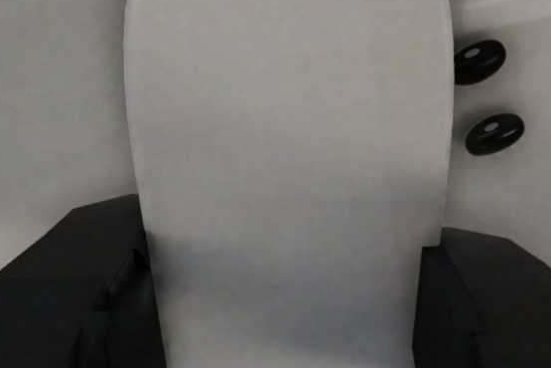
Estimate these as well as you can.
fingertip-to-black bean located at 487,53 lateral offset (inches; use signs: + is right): +1
